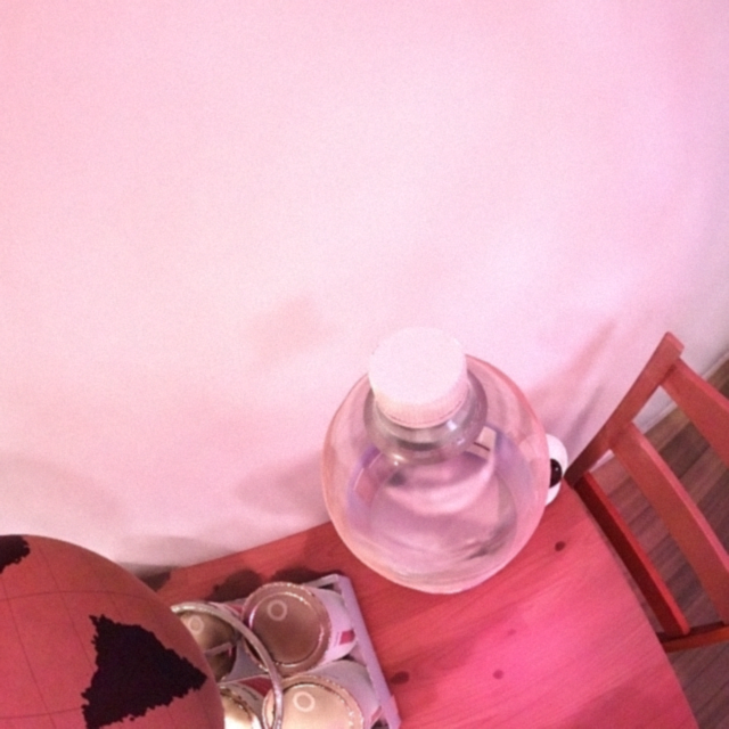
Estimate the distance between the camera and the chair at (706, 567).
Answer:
26.8 centimetres, roughly.
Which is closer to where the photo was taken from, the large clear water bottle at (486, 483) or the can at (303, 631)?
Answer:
The large clear water bottle is closer.
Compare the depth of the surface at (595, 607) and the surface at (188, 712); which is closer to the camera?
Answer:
The surface at (188, 712) sits closer.
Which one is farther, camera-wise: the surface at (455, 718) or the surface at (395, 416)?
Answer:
I think the surface at (455, 718).
